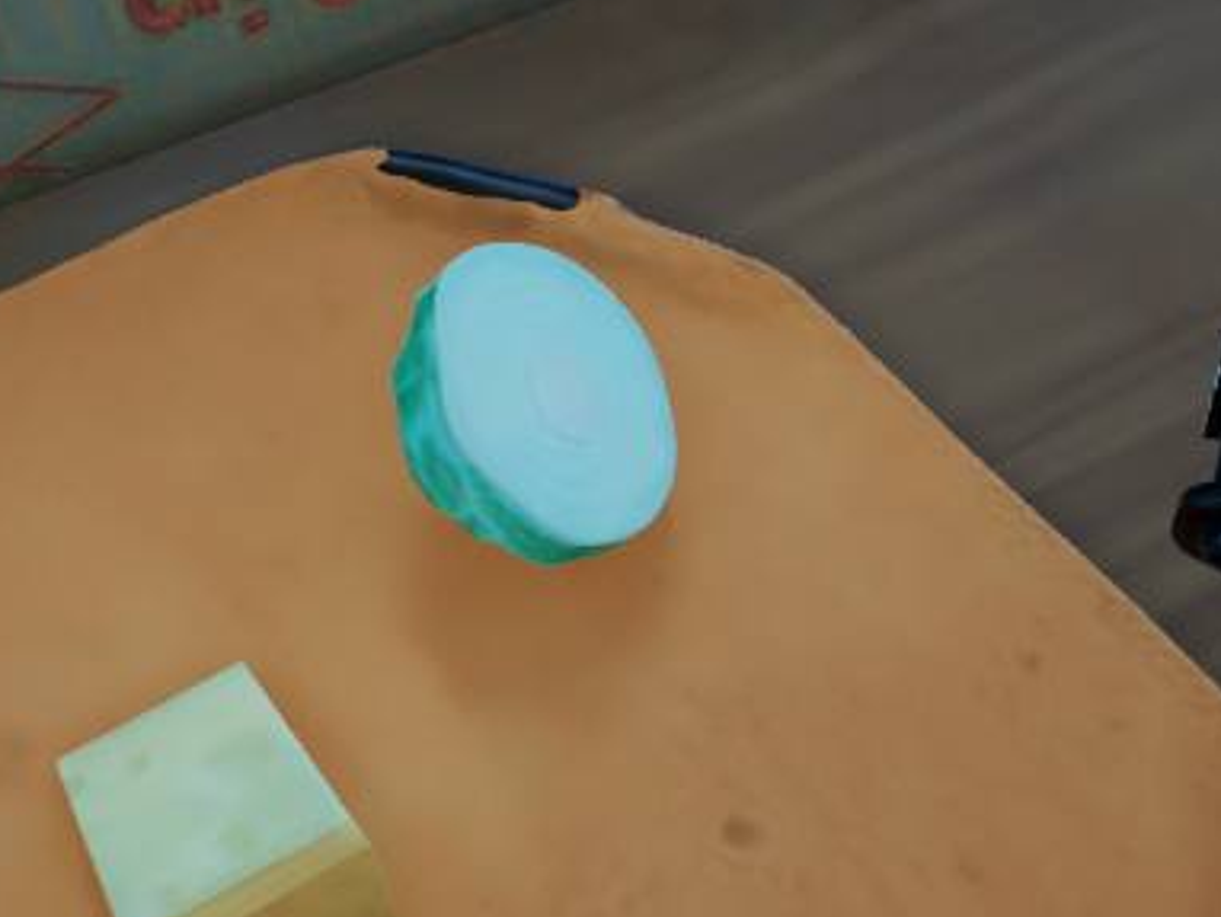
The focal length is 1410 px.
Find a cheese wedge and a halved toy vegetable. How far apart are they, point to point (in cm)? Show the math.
Cheese wedge: at (244, 896), depth ≈ 20.1 cm
Halved toy vegetable: at (551, 426), depth ≈ 23.9 cm
Offset in the image plane ≈ 8.2 cm
Depth offset = 23.9 - 20.1 = 3.8 cm
Straight-line distance = √(offset in the image plane² + depth offset²) = √(8.2² + 3.8²) = 9.0 cm
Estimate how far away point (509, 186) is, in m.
0.31
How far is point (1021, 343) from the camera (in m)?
0.30
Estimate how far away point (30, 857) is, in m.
0.23
